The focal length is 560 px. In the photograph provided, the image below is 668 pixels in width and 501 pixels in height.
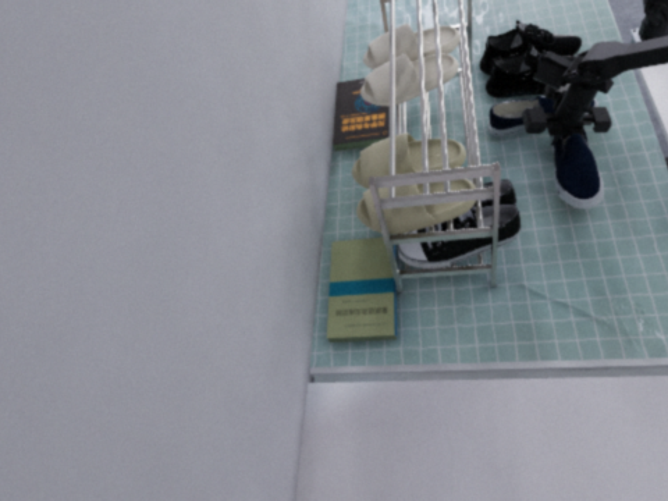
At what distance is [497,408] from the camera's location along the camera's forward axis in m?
1.127

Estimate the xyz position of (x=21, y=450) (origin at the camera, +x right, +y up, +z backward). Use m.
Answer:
(-0.253, -0.162, -0.443)

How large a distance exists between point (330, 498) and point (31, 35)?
95.4 cm

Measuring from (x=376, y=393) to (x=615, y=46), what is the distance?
2.746 feet

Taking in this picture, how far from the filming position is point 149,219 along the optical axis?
64.8cm

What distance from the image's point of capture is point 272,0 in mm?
1147

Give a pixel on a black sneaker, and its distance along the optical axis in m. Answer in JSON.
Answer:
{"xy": [505, 81], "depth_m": 1.528}

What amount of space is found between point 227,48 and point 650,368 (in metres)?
0.988

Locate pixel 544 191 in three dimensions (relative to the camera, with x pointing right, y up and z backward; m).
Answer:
(0.507, 0.143, -1.376)

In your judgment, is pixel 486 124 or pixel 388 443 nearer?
pixel 388 443

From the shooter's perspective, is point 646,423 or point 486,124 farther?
point 486,124

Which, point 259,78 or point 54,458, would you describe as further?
point 259,78

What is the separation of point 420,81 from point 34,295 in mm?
930

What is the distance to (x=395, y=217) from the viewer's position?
1.109 meters

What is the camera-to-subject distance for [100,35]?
577 mm

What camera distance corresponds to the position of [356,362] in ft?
4.081

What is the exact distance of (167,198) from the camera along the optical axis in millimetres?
692

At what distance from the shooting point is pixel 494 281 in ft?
4.083

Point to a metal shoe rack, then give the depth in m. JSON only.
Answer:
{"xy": [427, 176], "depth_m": 0.961}
